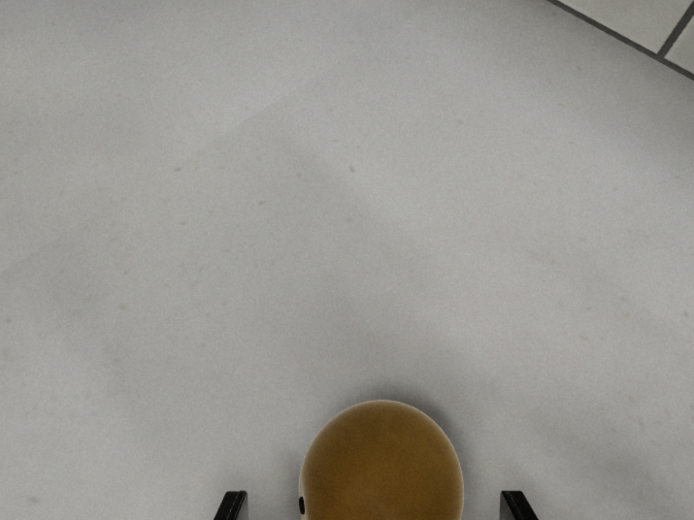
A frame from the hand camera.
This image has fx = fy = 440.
Which is further off, the spot at x=202, y=394 or the orange fruit @ x=366, y=478? Format: JSON
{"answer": "spot at x=202, y=394"}
Please report the distance between the lens and the spot at x=685, y=113. Use inches. Format: JSON
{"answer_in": 11.2}
which is nearer, the spot at x=128, y=341 or the spot at x=343, y=479
Format: JSON
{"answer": "spot at x=343, y=479"}
I need to know which is nearer the camera, the spot at x=671, y=418 or the spot at x=600, y=189. Format: JSON
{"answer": "spot at x=671, y=418"}
Say how far the spot at x=202, y=394 is from the orange fruit @ x=366, y=478. Use inches. Format: JSON
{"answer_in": 4.1}
What distance separates the spot at x=31, y=448 from the camera? Use inches. Format: JSON
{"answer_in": 8.0}
In three-dimensional space, how far apart are the spot at x=685, y=113 and the spot at x=128, y=341? Use inches. Format: JSON
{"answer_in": 14.5}
